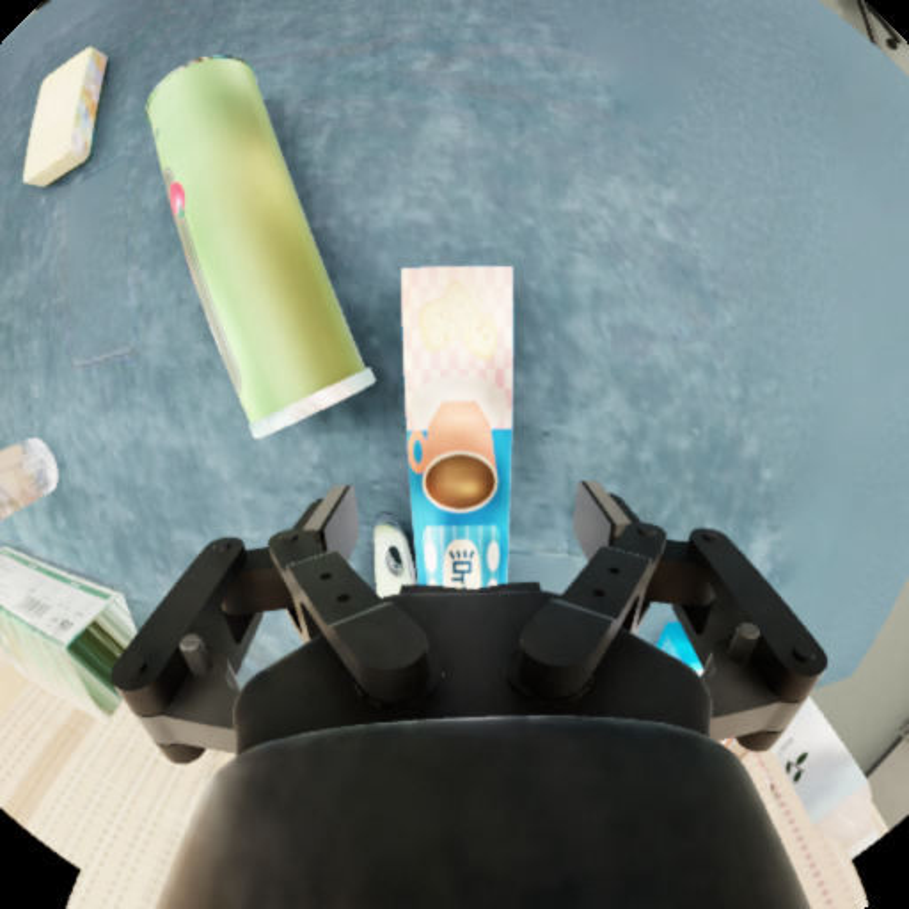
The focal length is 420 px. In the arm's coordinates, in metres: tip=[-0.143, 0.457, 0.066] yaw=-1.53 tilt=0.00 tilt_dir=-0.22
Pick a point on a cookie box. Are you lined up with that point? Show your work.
Cookie box: at (460, 407)
Spot straight below the gripper: (463, 456)
Gap right in the picture ~ -0.001 m
Gap up in the picture ~ 0.024 m
Picture right, in the arm's axes = (cos(yaw), sin(yaw)) = (cos(-1.53), sin(-1.53)) = (0.041, -0.999)
Picture up, in the arm's axes = (-sin(yaw), cos(yaw)) = (0.999, 0.041)
Move = gap right * picture right + gap up * picture up = -0.001 * (0.041, -0.999) + 0.024 * (0.999, 0.041) = (0.024, 0.002) m
Goal = tip + move = (-0.143, 0.457) + (0.024, 0.002) = (-0.119, 0.459) m
Length of the move = sqrt(0.024**2 + 0.002**2) = 0.024 m
Lined up (within 0.02 m)? 0.024 >= 0.02, so no
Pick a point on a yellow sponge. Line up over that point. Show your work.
Yellow sponge: at (77, 160)
Spot straight below the gripper: (463, 456)
Gap right in the picture ~ -0.293 m
Gap up in the picture ~ 0.236 m
Picture right, in the arm's axes = (cos(yaw), sin(yaw)) = (cos(-1.53), sin(-1.53)) = (0.041, -0.999)
Picture up, in the arm's axes = (-sin(yaw), cos(yaw)) = (0.999, 0.041)
Move = gap right * picture right + gap up * picture up = -0.293 * (0.041, -0.999) + 0.236 * (0.999, 0.041) = (0.224, 0.302) m
Goal = tip + move = (-0.143, 0.457) + (0.224, 0.302) = (0.081, 0.759) m
Length of the move = sqrt(0.224**2 + 0.302**2) = 0.376 m
Lined up before moving (within 0.02 m)? 0.376 >= 0.02, so no
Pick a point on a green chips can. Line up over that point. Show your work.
Green chips can: at (267, 276)
Spot straight below the gripper: (463, 456)
Gap right in the picture ~ -0.086 m
Gap up in the picture ~ 0.093 m
Picture right, in the arm's axes = (cos(yaw), sin(yaw)) = (cos(-1.53), sin(-1.53)) = (0.041, -0.999)
Picture up, in the arm's axes = (-sin(yaw), cos(yaw)) = (0.999, 0.041)
Move = gap right * picture right + gap up * picture up = -0.086 * (0.041, -0.999) + 0.093 * (0.999, 0.041) = (0.089, 0.090) m
Goal = tip + move = (-0.143, 0.457) + (0.089, 0.090) = (-0.054, 0.547) m
Length of the move = sqrt(0.089**2 + 0.090**2) = 0.127 m
Lined up before moving (within 0.02 m)? 0.127 >= 0.02, so no
